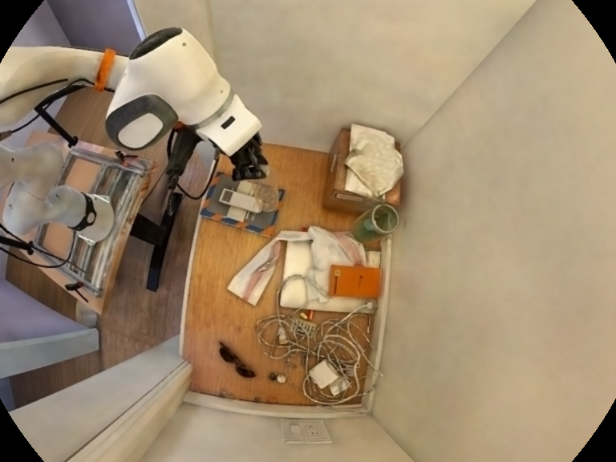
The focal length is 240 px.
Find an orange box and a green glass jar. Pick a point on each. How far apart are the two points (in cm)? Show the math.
Orange box: at (348, 279), depth ≈ 72.2 cm
Green glass jar: at (362, 229), depth ≈ 70.4 cm
Difference in the image plane ≈ 15.6 cm
Depth difference = 72.2 - 70.4 = 1.8 cm
Straight-line distance = √(difference in the image plane² + depth difference²) = √(15.6² + 1.8²) = 15.7 cm
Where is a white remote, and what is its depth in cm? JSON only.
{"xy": [233, 196], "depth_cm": 71.1}
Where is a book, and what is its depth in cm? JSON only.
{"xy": [241, 226], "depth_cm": 71.2}
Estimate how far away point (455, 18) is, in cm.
27.1
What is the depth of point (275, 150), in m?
0.823
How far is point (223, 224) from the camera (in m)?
0.737
